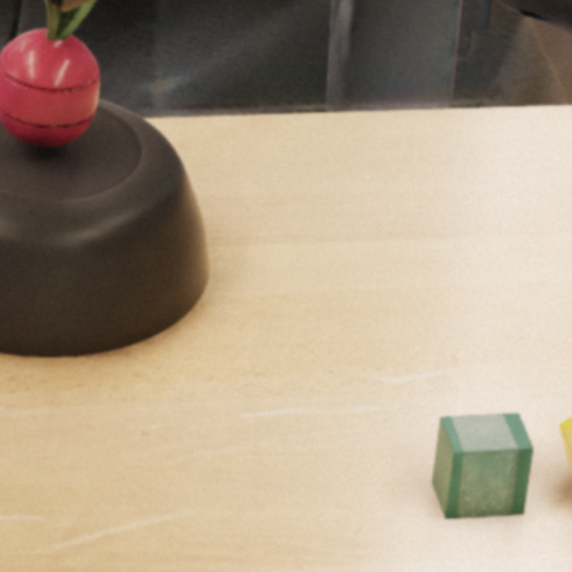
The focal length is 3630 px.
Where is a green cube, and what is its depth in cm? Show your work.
Location: (486, 479)
Edge pixels: (482, 415), (482, 516)
Size in pixels = 516 - 415 = 101 px
Actual size ≈ 4.6 cm
Distance = focal length · actual size / size in pixels = 3630 · 4.6 / 101 = 165.3 cm
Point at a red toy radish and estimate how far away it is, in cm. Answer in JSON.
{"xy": [65, 69], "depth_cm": 173.5}
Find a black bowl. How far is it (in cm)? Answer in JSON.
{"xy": [98, 257], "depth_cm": 173.0}
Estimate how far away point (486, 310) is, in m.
1.791
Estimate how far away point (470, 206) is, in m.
1.870
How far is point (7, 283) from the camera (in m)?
1.728
